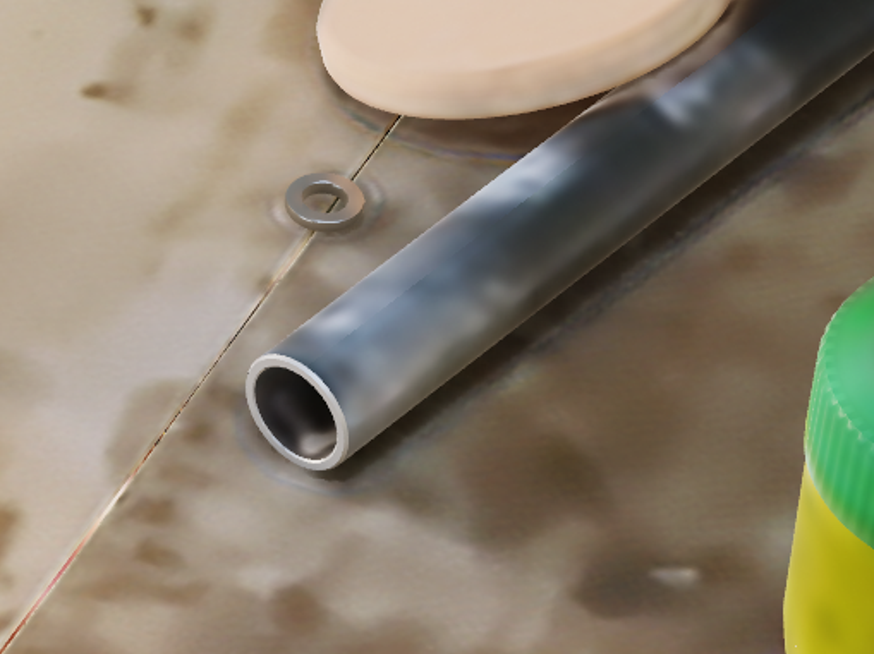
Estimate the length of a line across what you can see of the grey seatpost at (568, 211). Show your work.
Physical size ≈ 2.6 cm
Edge pixels: (526, 156), (604, 258)
Size in pixels = √((604 - 526)² + (258 - 156)²) = 128 px
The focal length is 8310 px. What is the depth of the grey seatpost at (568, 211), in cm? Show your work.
Depth = focal length · physical size / size in pixels = 8310 · 2.6 / 128 = 168.8 cm
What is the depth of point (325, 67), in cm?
176.7
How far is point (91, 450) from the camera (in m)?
1.676
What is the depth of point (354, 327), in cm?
166.4
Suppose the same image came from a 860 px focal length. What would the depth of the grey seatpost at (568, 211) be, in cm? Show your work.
Depth = focal length · physical size / size in pixels = 860 · 2.6 / 128 = 17.5 cm
